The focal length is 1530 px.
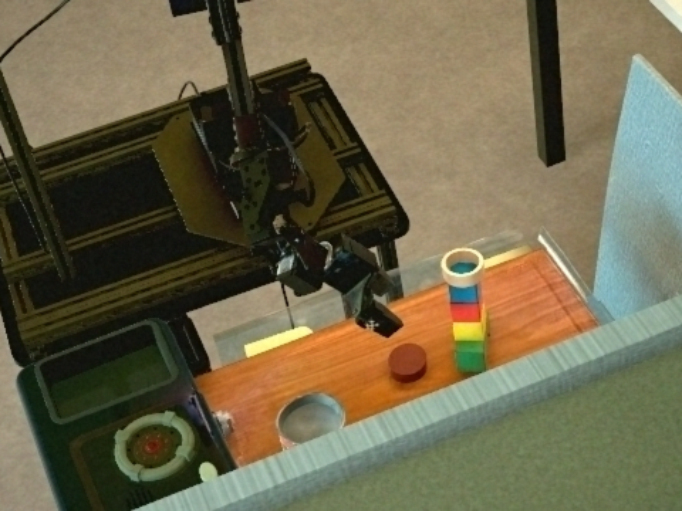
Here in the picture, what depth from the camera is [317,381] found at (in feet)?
5.405

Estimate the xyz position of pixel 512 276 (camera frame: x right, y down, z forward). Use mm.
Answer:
(191, 23, 1718)

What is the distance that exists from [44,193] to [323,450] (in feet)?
2.290

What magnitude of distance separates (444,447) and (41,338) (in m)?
0.723

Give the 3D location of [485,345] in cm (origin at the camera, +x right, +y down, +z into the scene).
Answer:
(15.1, 9.5, 161.2)

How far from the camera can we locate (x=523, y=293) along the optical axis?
5.567 feet

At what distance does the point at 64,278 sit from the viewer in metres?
1.841

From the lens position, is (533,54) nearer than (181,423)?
No

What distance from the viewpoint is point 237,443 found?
1601mm

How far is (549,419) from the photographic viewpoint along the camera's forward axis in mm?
1181

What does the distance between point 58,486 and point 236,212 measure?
0.421 m

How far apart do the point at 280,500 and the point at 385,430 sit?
0.096 m

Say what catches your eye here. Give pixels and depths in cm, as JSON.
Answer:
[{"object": "blue cube", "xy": [461, 295], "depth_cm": 156.9}, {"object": "round block", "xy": [405, 371], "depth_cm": 162.1}, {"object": "toy stove", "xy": [138, 405], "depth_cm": 160.2}, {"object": "arch block", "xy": [465, 362], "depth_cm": 161.5}]

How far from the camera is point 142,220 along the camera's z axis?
187.0 centimetres

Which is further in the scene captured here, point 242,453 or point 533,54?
point 533,54

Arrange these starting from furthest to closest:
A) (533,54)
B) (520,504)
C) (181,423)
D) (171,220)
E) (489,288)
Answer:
(533,54) → (171,220) → (489,288) → (181,423) → (520,504)

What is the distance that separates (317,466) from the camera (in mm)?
1165

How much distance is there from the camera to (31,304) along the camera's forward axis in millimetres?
1833
